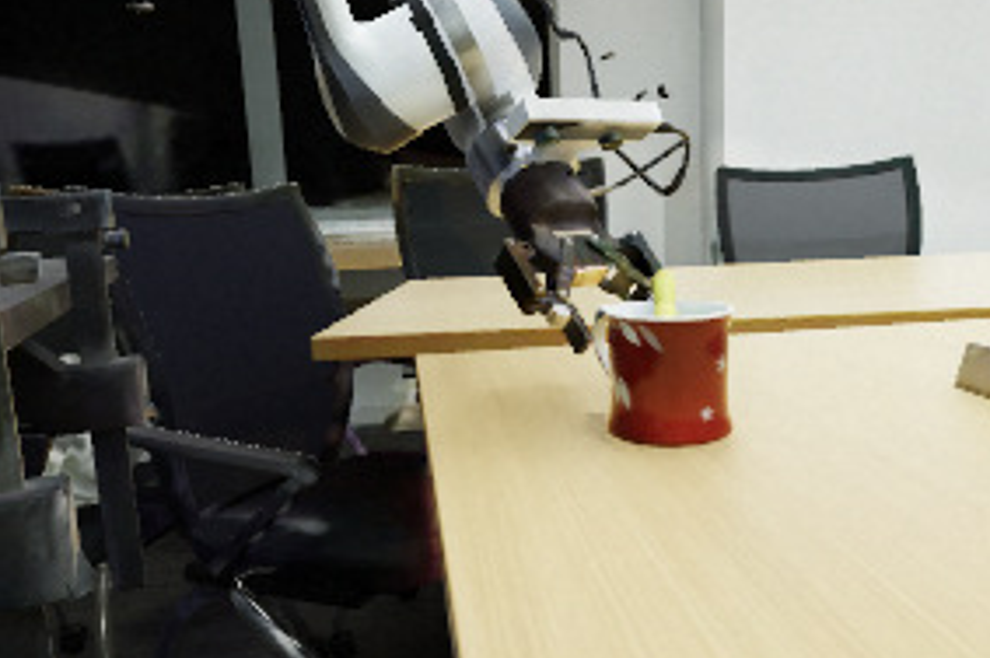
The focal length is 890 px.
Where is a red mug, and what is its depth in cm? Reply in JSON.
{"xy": [680, 407], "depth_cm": 60.6}
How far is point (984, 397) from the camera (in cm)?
71.2
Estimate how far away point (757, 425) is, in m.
0.662
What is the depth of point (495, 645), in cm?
36.1
